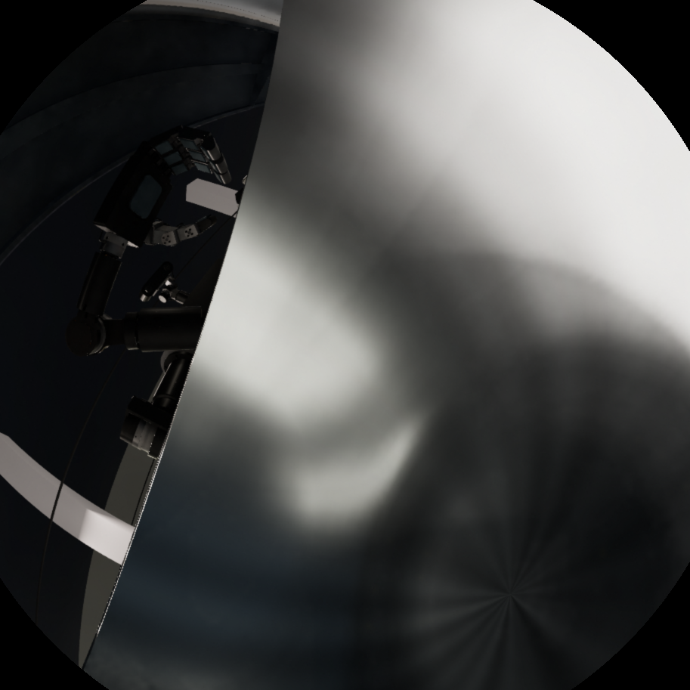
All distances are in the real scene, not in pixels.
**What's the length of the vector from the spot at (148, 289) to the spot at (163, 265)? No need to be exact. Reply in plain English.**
Around 0.10 m, point to point.

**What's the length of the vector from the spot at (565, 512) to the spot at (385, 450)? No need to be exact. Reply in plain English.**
Around 0.04 m, point to point.

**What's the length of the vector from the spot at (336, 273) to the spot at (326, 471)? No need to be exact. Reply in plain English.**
Around 0.05 m, point to point.

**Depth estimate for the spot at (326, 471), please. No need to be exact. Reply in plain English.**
About 0.07 m.

